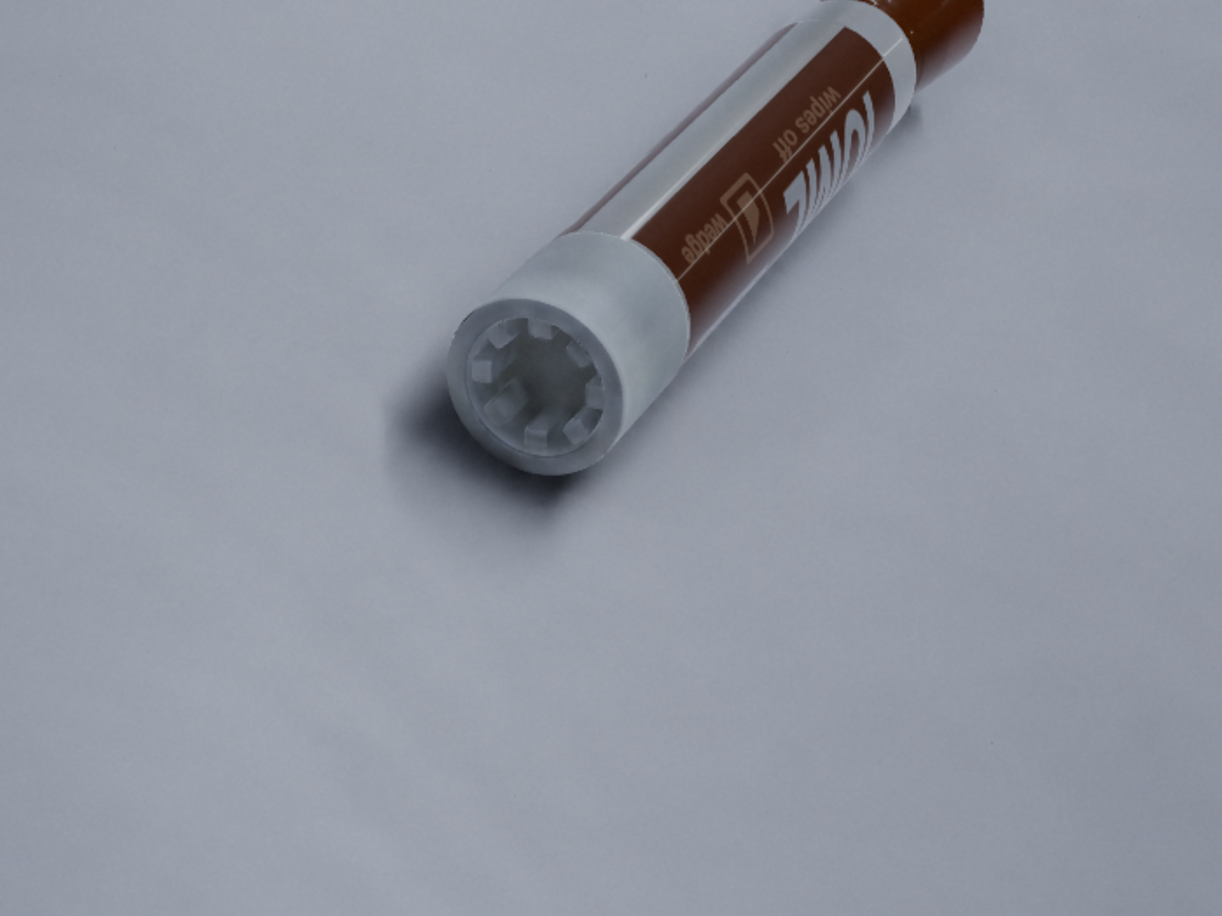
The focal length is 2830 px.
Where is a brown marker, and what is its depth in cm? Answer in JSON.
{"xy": [600, 319], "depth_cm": 25.8}
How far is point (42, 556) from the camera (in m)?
0.236
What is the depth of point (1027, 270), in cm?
33.3
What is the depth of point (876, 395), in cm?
30.1
